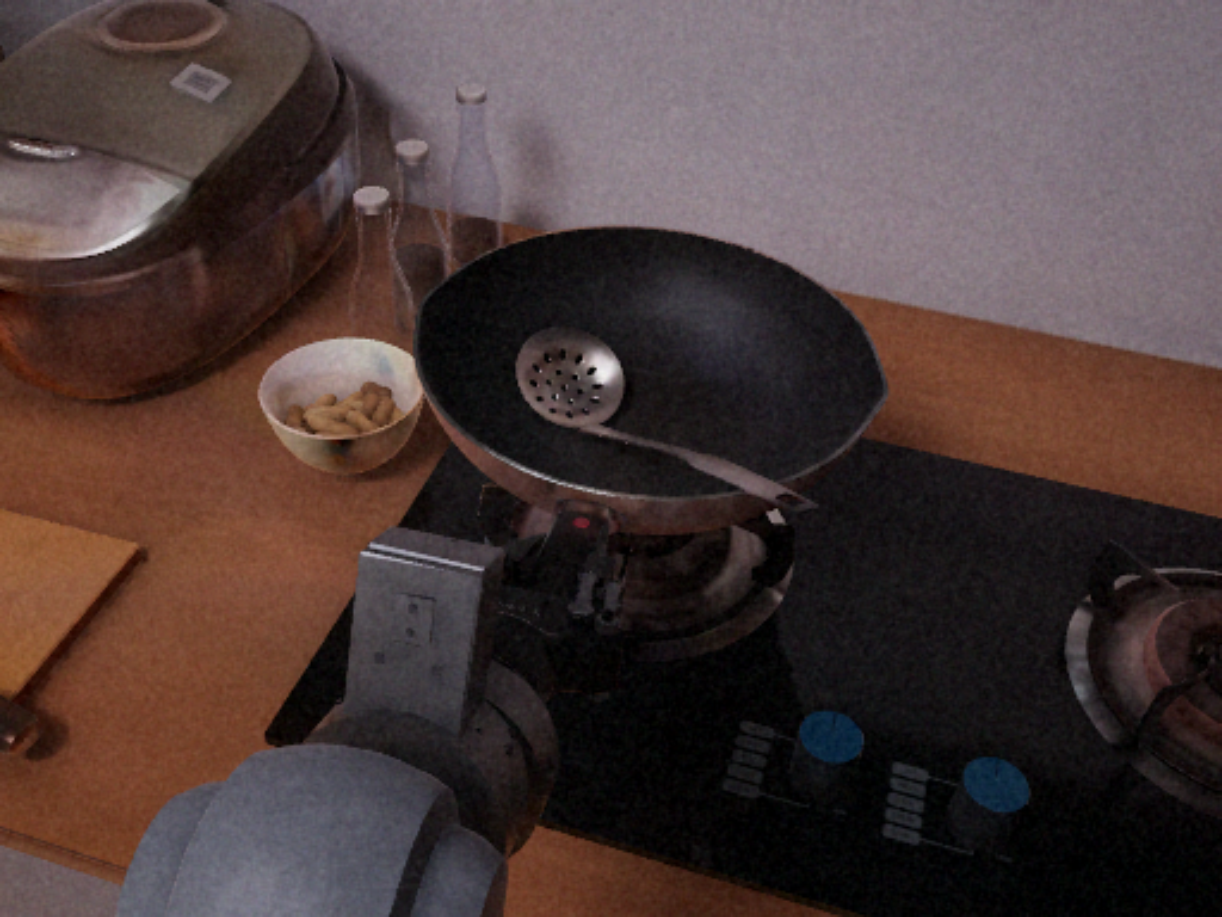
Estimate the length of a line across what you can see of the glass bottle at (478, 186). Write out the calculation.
Real size ≈ 4.7 cm
Endpoints: (446, 186), (500, 186)
Apparent size = 500 − 446 = 54 px
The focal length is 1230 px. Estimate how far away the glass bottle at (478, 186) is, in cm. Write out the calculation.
Distance from the camera = focal length × real size ÷ apparent size = 1230 × 4.7 ÷ 54 = 107.1 cm
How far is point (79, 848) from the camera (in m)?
0.673
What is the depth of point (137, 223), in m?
0.858
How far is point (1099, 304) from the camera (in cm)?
106.9
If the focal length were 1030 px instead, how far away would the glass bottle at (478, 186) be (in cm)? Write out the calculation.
Distance from the camera = focal length × real size ÷ apparent size = 1030 × 4.7 ÷ 54 = 89.6 cm
